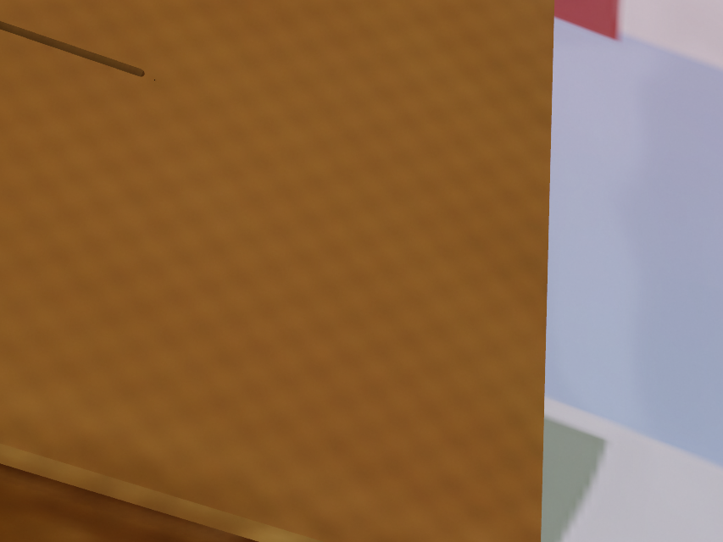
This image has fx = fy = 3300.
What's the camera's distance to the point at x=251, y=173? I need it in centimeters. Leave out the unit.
49.7

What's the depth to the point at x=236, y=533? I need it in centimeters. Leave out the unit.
45.8

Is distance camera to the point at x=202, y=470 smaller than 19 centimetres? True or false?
False.

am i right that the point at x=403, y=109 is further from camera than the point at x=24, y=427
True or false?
True.

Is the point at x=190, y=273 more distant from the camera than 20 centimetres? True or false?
True.

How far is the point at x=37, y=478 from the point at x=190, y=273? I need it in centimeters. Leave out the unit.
4.2

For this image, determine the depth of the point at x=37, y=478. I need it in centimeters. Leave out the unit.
45.6

